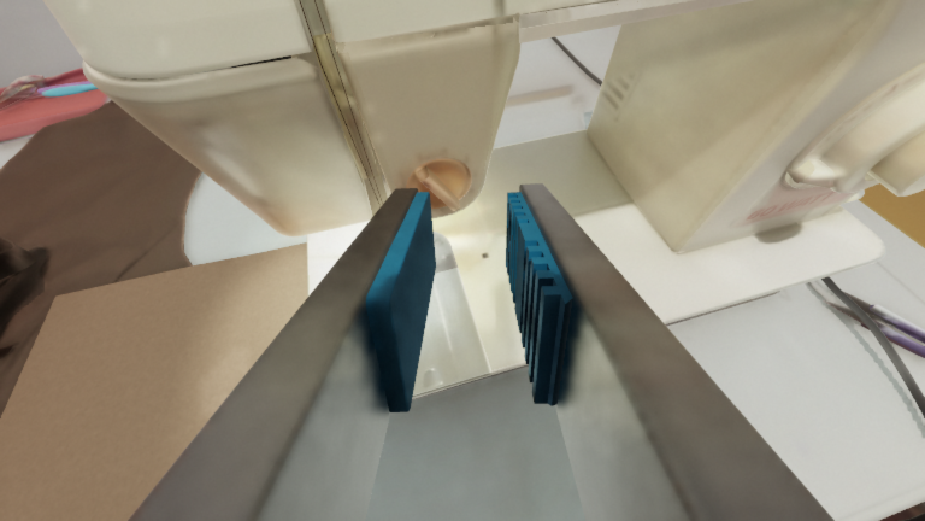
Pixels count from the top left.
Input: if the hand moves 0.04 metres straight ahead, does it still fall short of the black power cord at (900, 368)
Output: yep
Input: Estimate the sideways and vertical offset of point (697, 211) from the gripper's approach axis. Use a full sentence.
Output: The alignment correction needed for point (697, 211) in the tool frame is 0.131 metres to the right and 0.030 metres down.
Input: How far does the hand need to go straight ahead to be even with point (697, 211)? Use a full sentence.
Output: The forward distance from the fingertips along the gripper's axis to point (697, 211) is 0.100 metres.
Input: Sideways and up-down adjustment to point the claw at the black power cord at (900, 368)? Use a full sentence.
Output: To face the black power cord at (900, 368) head-on, the hand should translate 0.303 metres to the right and 0.141 metres down.
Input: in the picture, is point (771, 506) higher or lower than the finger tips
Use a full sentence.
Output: In the picture, point (771, 506) appears lower than the finger tips.
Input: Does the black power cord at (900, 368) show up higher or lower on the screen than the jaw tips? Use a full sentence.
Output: In the image, the black power cord at (900, 368) appears lower than the jaw tips.
